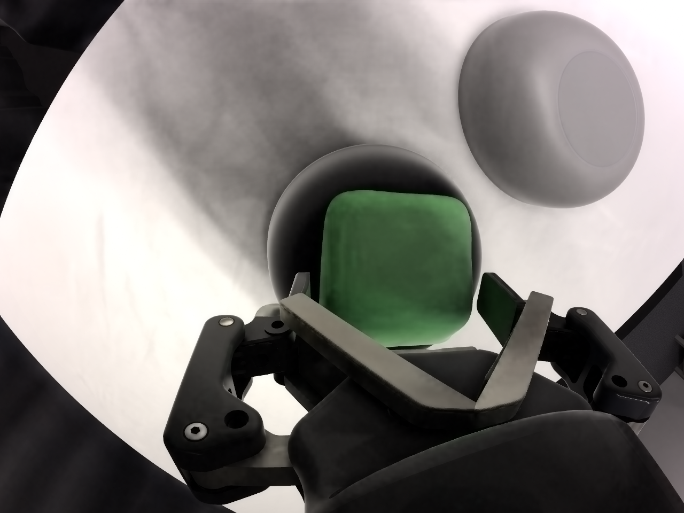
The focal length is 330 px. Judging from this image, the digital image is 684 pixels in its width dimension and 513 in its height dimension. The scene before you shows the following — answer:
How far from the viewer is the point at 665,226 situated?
0.26 meters

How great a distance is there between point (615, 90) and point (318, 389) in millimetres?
257

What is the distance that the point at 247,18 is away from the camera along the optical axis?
199 millimetres

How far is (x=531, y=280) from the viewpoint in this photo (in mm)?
280

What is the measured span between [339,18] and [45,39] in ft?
0.84

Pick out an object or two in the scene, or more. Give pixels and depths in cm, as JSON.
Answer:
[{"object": "green rounded square block", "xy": [399, 245], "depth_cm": 15.9}]

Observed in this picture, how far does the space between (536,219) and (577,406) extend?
0.756 feet

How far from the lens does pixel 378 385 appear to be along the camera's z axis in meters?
0.07

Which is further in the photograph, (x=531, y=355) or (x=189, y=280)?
(x=189, y=280)

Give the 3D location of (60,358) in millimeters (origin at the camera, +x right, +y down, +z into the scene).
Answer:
(-364, 132, 311)

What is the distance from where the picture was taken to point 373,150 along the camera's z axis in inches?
8.54

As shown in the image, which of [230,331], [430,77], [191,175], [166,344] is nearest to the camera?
[230,331]

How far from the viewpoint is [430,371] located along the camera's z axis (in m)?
0.09

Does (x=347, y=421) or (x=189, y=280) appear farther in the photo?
(x=189, y=280)

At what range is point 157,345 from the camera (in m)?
0.30

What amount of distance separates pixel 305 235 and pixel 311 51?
0.449 ft

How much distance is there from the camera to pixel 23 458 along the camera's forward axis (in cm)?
30.6

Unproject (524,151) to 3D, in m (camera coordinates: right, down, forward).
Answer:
(0.118, -0.068, 0.186)
